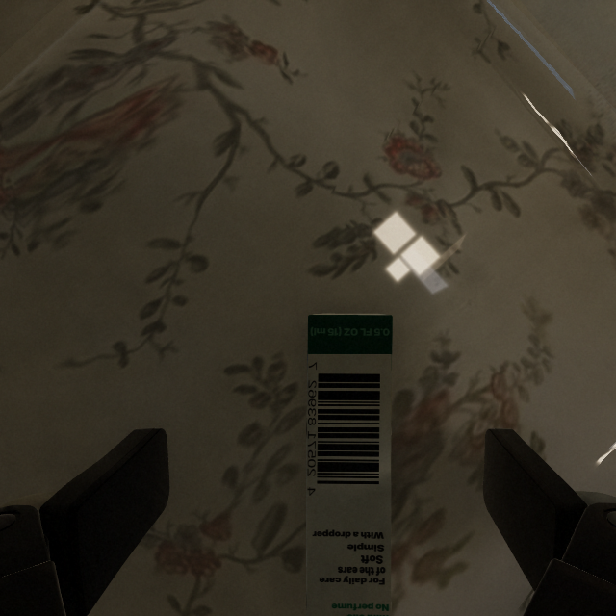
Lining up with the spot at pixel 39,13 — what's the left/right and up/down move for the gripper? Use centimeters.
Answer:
left 11.4 cm; up 15.1 cm
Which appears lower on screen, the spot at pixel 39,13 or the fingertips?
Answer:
the fingertips
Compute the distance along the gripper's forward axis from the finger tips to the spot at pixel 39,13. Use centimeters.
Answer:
approx. 5.3 cm
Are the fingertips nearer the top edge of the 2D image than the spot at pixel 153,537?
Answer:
yes
